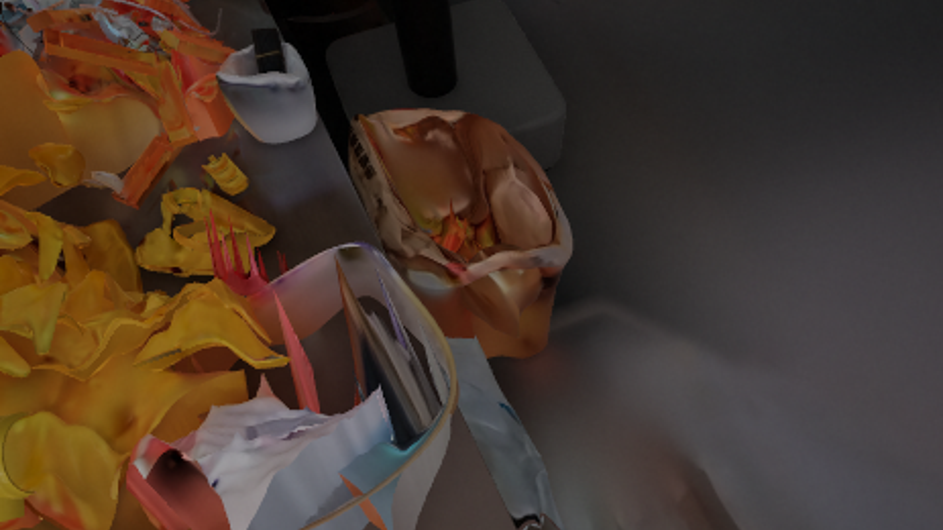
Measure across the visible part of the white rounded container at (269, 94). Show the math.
Actual span ≈ 13.5 cm
Edge pixels: (250, 46), (288, 140)
Span in pixels = √((288 - 250)² + (140 - 46)²) = 101 px
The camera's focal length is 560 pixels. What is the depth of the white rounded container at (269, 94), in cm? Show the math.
Depth = focal length · actual span / span in pixels = 560 · 13.5 / 101 = 74.9 cm
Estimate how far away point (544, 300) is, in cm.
113.7
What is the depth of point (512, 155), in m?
1.064
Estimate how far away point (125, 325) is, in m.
0.510
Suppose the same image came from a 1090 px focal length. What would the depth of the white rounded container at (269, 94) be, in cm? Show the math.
Depth = focal length · actual span / span in pixels = 1090 · 13.5 / 101 = 145.7 cm
